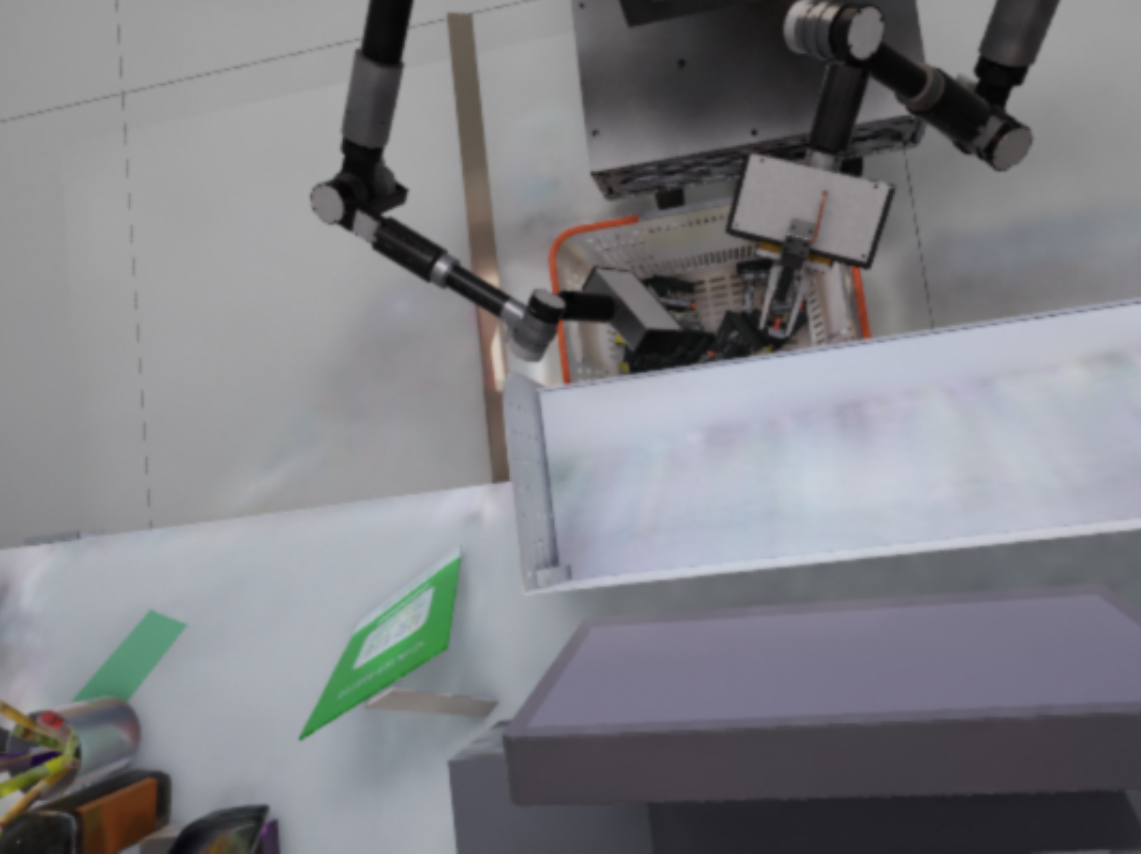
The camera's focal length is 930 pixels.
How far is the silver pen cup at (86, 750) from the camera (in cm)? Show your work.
Actual size ≈ 8.2 cm
Edge pixels: (76, 702), (93, 781)
Size in the image = √((93 - 76)² + (781 - 702)²) = 81 px
Distance from the camera = focal length × actual size / size in the image = 930 × 8.2 / 81 = 94.1 cm
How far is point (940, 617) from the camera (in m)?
0.617
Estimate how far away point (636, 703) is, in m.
0.525
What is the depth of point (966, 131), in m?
1.066
